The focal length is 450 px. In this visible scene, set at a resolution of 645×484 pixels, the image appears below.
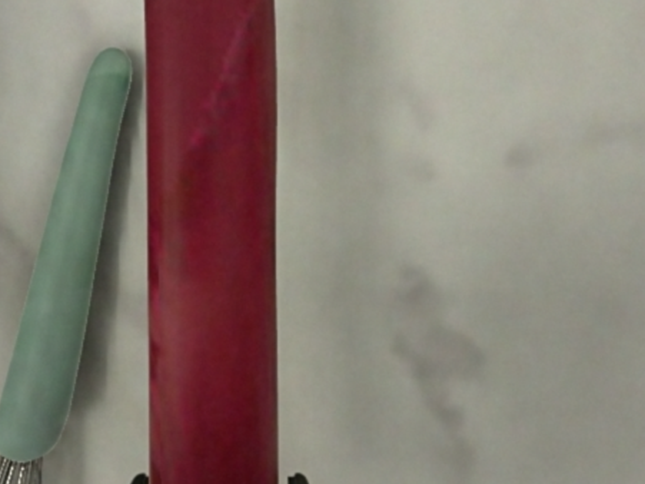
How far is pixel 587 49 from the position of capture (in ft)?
0.47

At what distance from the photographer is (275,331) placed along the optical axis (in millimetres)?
69

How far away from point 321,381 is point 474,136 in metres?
0.10

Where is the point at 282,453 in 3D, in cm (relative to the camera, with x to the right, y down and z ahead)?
(-1.8, 7.0, 17.8)

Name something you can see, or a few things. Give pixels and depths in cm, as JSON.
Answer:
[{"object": "whisk", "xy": [60, 257], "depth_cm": 12.9}]

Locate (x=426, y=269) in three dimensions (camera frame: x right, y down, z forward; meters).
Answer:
(0.031, 0.005, 0.162)

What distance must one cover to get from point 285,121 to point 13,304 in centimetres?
12.0

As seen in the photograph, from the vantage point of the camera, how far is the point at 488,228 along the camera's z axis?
0.521ft

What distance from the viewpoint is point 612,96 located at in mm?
149

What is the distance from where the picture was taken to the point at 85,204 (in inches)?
5.04

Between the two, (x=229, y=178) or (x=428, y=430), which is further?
(x=428, y=430)

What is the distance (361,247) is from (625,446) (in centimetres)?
10.6

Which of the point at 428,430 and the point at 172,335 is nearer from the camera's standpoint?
the point at 172,335

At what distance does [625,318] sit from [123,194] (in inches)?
6.64

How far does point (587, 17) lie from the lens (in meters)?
0.14

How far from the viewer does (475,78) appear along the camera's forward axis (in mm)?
144

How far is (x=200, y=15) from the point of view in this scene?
50 millimetres
